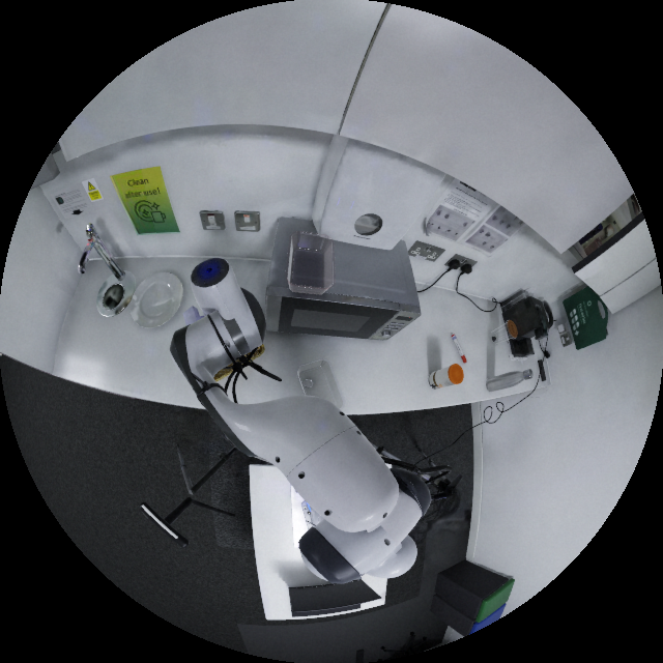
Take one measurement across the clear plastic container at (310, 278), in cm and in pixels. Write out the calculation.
Real span: about 12.0 cm
Edge pixels: (285, 262), (334, 262)
Span in the image = 334 - 285 = 49 px
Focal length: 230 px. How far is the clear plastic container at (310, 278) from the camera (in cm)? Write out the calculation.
Distance from the camera = focal length * real span / span in the image = 230 * 12.0 / 49 = 56.3 cm
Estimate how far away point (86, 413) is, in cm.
100.6
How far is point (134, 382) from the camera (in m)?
0.567
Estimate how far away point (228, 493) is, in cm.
118.6
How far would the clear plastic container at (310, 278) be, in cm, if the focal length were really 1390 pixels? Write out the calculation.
Distance from the camera = focal length * real span / span in the image = 1390 * 12.0 / 49 = 340.4 cm
